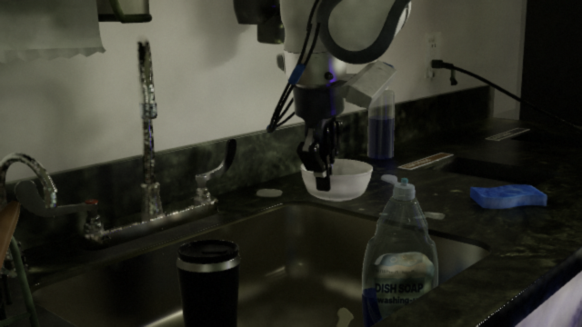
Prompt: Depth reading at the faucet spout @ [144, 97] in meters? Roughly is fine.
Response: 0.87 m

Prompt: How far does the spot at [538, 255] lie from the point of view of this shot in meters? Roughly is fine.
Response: 0.91 m

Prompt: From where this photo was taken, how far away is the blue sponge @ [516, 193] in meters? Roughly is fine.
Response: 1.14 m

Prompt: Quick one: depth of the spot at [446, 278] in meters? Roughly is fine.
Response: 1.02 m

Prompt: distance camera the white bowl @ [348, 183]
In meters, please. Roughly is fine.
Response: 1.04 m

